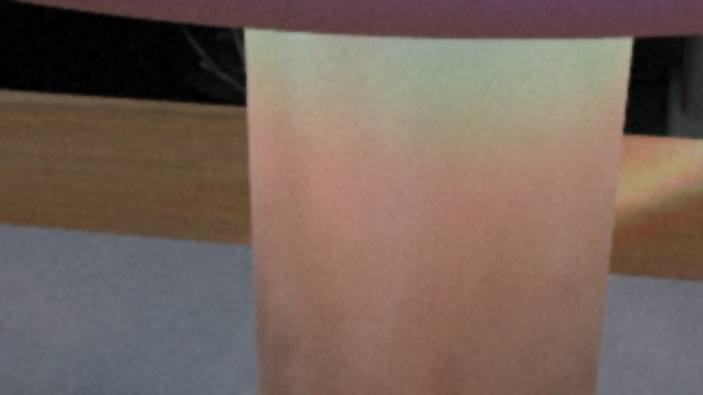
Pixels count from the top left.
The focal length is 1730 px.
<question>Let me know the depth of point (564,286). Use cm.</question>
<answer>The camera is 10.3 centimeters from point (564,286).</answer>
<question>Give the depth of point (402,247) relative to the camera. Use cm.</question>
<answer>The camera is 9.8 centimeters from point (402,247).</answer>
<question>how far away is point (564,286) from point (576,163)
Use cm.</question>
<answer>Roughly 0.8 centimeters in a straight line.</answer>
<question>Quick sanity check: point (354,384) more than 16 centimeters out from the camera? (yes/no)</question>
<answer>no</answer>
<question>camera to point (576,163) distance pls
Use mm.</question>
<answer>About 99 millimeters.</answer>
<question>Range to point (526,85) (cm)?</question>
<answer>9.4 centimeters from the camera.</answer>
